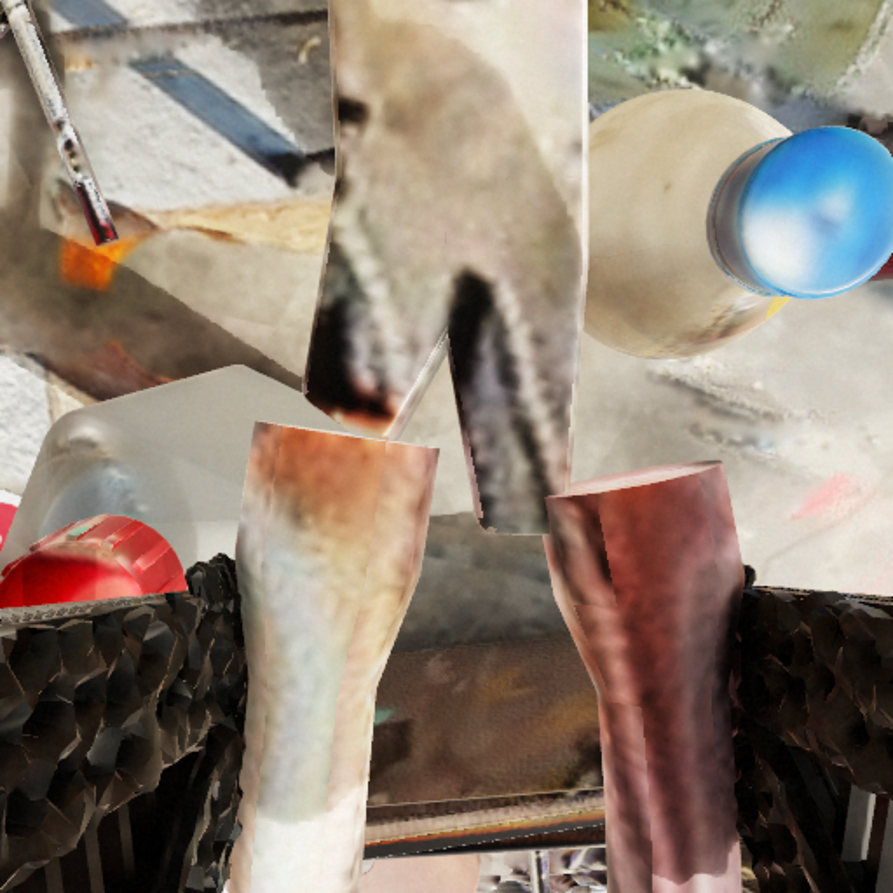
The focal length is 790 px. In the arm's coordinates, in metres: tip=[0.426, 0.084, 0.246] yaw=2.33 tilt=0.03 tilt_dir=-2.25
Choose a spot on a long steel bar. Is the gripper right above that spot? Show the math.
Long steel bar: pixel (60, 109)
Spot straight below the gripper: (457, 353)
Offset right in the picture ~ -0.180 m
Offset up in the picture ~ 0.110 m
Picture right, in the arm's axes = (cos(yaw), sin(yaw)) = (cos(2.33), sin(2.33)) = (-0.688, 0.725)
Picture up, in the arm's axes = (-sin(yaw), cos(yaw)) = (-0.725, -0.688)
Move = offset right * picture right + offset up * picture up = -0.180 * (-0.688, 0.725) + 0.110 * (-0.725, -0.688) = (0.044, -0.206) m
Target = tip + move = (0.426, 0.084) + (0.044, -0.206) = (0.470, -0.122) m
Length of the move = sqrt(0.044**2 + (-0.206)**2) = 0.211 m
Lined up (within 0.02 m)? 0.211 >= 0.02, so no
